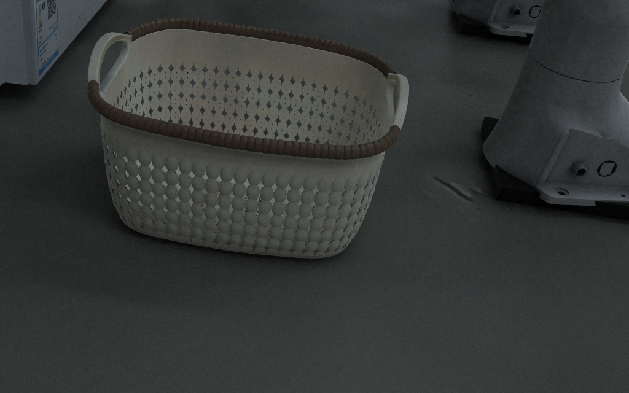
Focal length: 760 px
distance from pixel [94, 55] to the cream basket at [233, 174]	176mm
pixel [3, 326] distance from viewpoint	641mm
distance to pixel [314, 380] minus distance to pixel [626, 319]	-119mm
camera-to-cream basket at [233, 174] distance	679mm
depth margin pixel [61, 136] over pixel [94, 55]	178mm
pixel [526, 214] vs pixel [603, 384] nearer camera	Pixel [603, 384]
